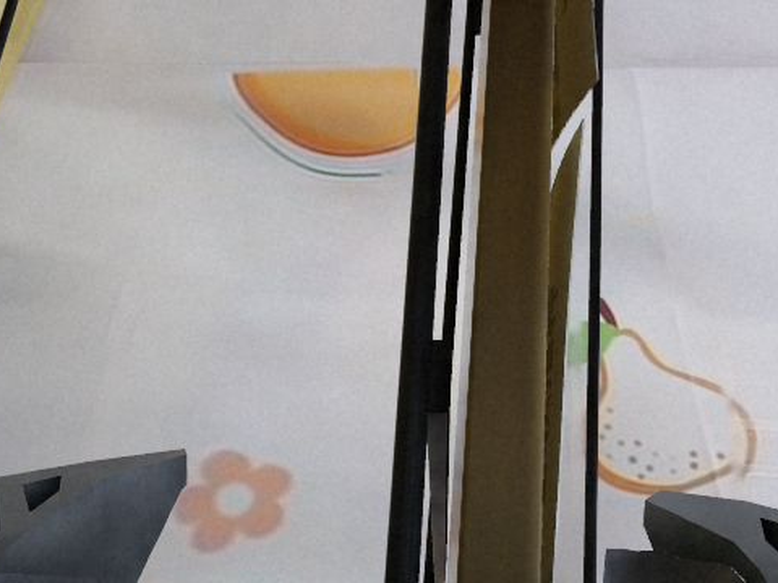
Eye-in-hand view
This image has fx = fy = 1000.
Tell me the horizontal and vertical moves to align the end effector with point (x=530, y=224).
Adjust 0.6 inches to the right and 1.4 inches up.

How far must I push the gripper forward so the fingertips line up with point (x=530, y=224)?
Close to 0.7 inches.

